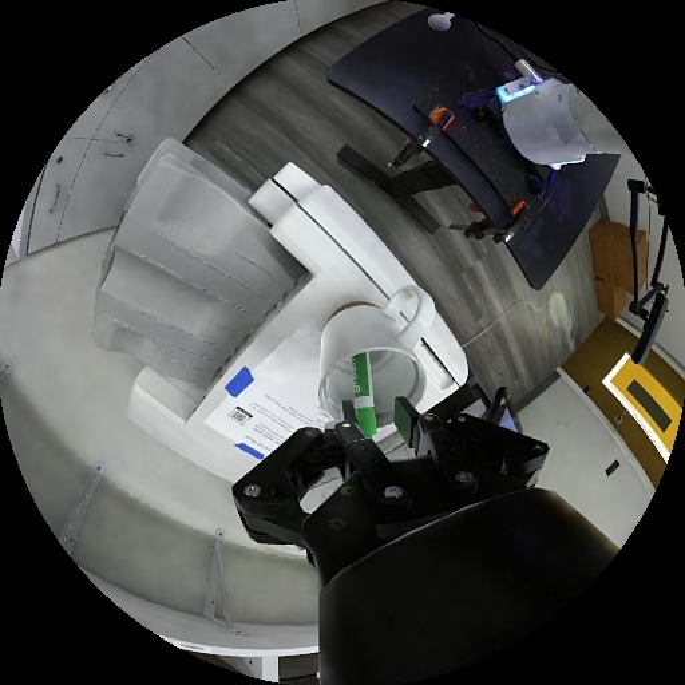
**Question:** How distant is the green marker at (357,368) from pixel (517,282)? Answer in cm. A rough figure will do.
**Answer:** 164 centimeters.

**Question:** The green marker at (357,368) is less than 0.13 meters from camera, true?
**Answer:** No.

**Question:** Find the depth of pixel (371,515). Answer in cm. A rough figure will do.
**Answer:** 6 centimeters.

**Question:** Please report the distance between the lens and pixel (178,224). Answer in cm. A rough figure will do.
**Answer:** 23 centimeters.

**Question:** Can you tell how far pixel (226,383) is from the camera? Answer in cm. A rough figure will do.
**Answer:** 31 centimeters.

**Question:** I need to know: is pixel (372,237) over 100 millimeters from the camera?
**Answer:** Yes.

